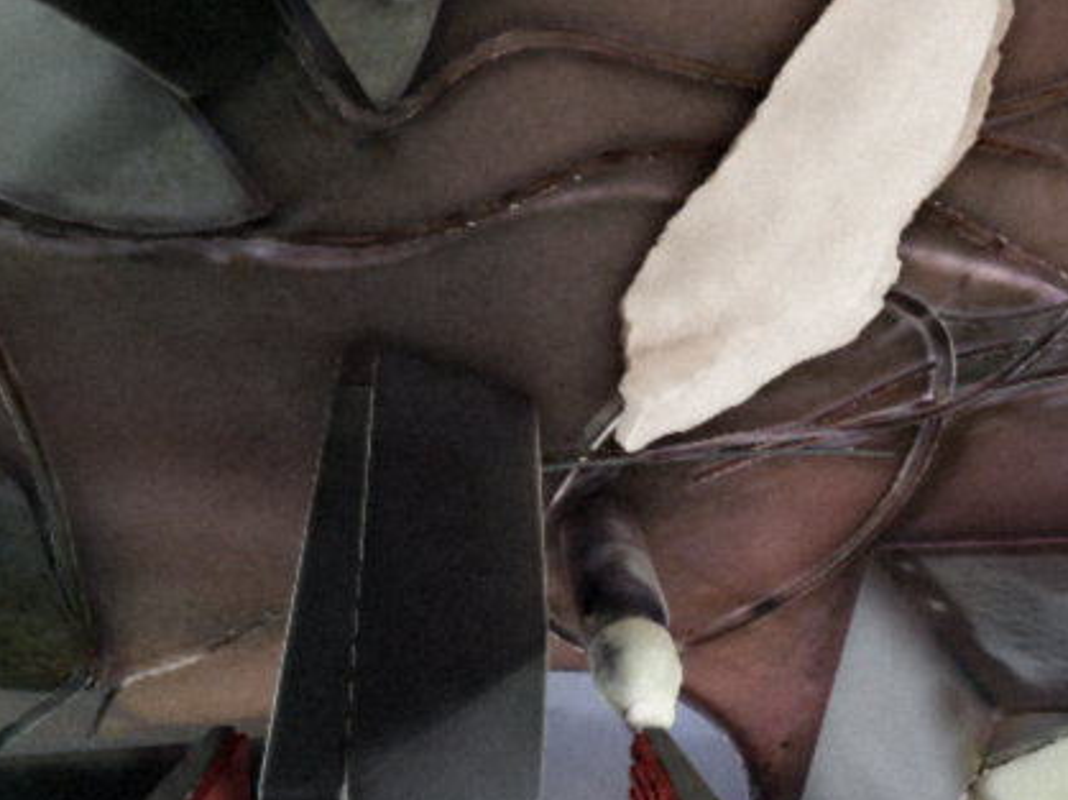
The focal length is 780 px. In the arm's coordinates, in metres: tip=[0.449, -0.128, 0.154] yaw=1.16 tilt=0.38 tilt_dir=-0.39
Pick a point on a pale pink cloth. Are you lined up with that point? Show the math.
Pale pink cloth: pixel (841, 149)
Where the gripper would land: (447, 436)
Gap right in the picture: about 0.124 m
Gap up in the picture: about 0.111 m
Picture right, in the arm's axes = (cos(yaw), sin(yaw)) = (cos(1.16), sin(1.16)) = (0.399, 0.917)
Picture up, in the arm's axes = (-sin(yaw), cos(yaw)) = (-0.917, 0.399)
Move = gap right * picture right + gap up * picture up = 0.124 * (0.399, 0.917) + 0.111 * (-0.917, 0.399) = (-0.052, 0.158) m
Target = tip + move = (0.449, -0.128) + (-0.052, 0.158) = (0.397, 0.030) m
Distance to move = sqrt((-0.052)^2 + 0.158^2) = 0.166 m
Lined up (within 0.02 m)? 0.166 >= 0.02, so no
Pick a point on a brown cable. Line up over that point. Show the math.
Brown cable: pixel (604, 162)
Where the gripper would land: (447, 436)
Gap right in the picture: about 0.055 m
Gap up in the picture: about 0.105 m
Picture right, in the arm's axes = (cos(yaw), sin(yaw)) = (cos(1.16), sin(1.16)) = (0.399, 0.917)
Picture up, in the arm's axes = (-sin(yaw), cos(yaw)) = (-0.917, 0.399)
Move = gap right * picture right + gap up * picture up = 0.055 * (0.399, 0.917) + 0.105 * (-0.917, 0.399) = (-0.074, 0.092) m
Target = tip + move = (0.449, -0.128) + (-0.074, 0.092) = (0.375, -0.036) m
Distance to move = sqrt((-0.074)^2 + 0.092^2) = 0.118 m
Lined up already (within 0.02 m)? 0.118 >= 0.02, so no
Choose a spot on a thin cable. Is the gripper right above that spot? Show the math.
Thin cable: pixel (300, 42)
Where the gripper would land: (447, 436)
Gap right in the picture: about -0.041 m
Gap up in the picture: about 0.140 m
Picture right, in the arm's axes = (cos(yaw), sin(yaw)) = (cos(1.16), sin(1.16)) = (0.399, 0.917)
Picture up, in the arm's axes = (-sin(yaw), cos(yaw)) = (-0.917, 0.399)
Move = gap right * picture right + gap up * picture up = -0.041 * (0.399, 0.917) + 0.140 * (-0.917, 0.399) = (-0.145, 0.018) m
Target = tip + move = (0.449, -0.128) + (-0.145, 0.018) = (0.304, -0.110) m
Distance to move = sqrt((-0.145)^2 + 0.018^2) = 0.146 m
Lined up (within 0.02 m)? 0.146 >= 0.02, so no
